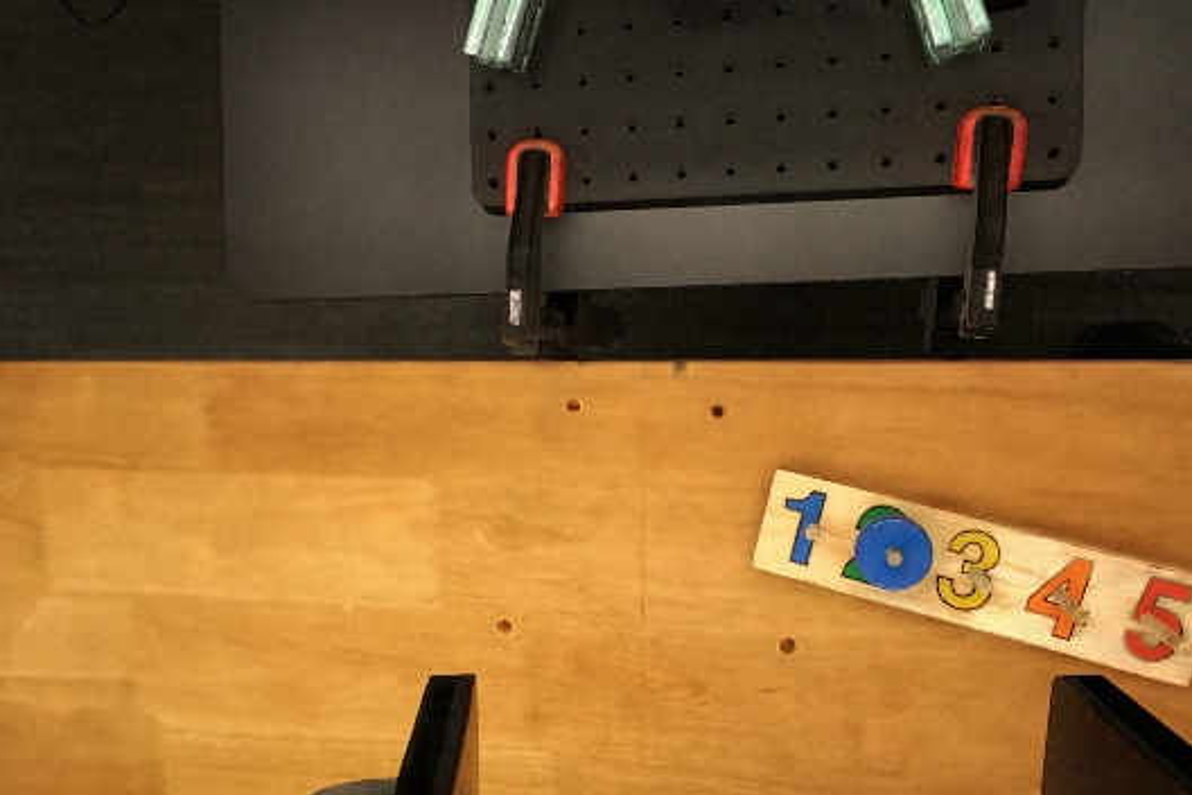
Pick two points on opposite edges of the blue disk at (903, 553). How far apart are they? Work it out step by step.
Physical size ≈ 3.8 cm
Opposite edges: (853, 553), (932, 553)
Apparent size = 932 - 853 = 79 px
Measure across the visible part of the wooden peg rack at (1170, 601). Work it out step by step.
Physical size ≈ 5.6 cm
Opposite edges: (973, 627), (1000, 519)
Apparent size = sqrt((1000 - 973)^2 + (627 - 519)^2) = 111 px
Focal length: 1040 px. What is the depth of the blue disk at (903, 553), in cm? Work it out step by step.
Distance = focal length * physical size / apparent size = 1040 * 3.8 / 79 = 50.0 cm
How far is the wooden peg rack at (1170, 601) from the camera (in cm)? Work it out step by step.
Distance = focal length * physical size / apparent size = 1040 * 5.6 / 111 = 52.5 cm
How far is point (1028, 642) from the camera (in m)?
0.52
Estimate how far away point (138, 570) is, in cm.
64.6
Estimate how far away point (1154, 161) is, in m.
0.50
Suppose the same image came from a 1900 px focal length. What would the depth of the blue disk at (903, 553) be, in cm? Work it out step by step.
Distance = focal length * physical size / apparent size = 1900 * 3.8 / 79 = 91.4 cm
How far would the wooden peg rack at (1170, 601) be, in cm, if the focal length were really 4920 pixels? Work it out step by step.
Distance = focal length * physical size / apparent size = 4920 * 5.6 / 111 = 248.2 cm
